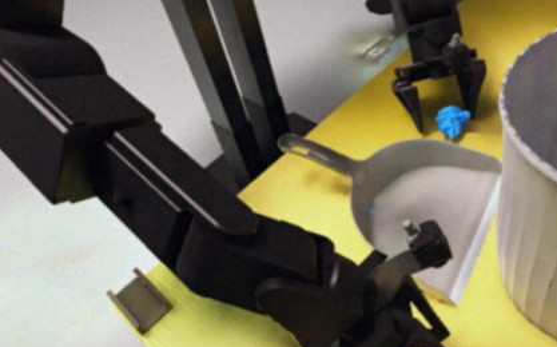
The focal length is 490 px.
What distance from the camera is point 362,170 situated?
0.658m

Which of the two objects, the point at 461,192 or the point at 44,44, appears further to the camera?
the point at 461,192

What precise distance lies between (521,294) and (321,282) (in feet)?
0.753

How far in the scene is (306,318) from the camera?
39.4cm

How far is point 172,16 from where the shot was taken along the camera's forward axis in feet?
2.898

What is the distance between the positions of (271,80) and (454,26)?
0.443 metres

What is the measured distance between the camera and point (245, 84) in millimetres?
1068

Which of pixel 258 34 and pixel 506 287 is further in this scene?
pixel 258 34

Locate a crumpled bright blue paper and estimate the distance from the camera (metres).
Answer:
(449, 123), 0.715 metres

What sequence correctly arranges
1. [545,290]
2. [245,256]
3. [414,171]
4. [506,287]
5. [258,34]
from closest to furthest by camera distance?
[245,256], [545,290], [506,287], [414,171], [258,34]

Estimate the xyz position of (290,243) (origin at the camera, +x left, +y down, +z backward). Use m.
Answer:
(-0.010, 0.058, -0.405)

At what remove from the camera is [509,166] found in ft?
1.366

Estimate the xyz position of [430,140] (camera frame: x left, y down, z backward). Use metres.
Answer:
(-0.205, -0.044, -0.672)

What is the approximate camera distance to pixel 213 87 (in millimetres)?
956

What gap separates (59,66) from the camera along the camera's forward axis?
18.43 inches

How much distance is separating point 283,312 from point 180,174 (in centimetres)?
14.0

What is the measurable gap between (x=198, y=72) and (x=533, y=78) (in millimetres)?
644

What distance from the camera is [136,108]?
45.6 centimetres
